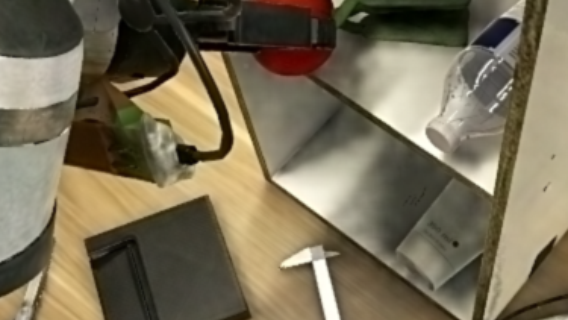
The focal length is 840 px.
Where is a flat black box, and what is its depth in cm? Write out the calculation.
Position in the image: (199, 290)
Opposite edges: (103, 313), (234, 266)
Size in the image = sqrt((234 - 103)^2 + (313 - 266)^2) = 139 px
Physical size ≈ 14.8 cm
Distance = focal length * physical size / size in the image = 840 * 14.8 / 139 = 89.4 cm
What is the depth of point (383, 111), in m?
0.643
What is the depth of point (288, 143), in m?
0.950
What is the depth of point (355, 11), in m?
0.651
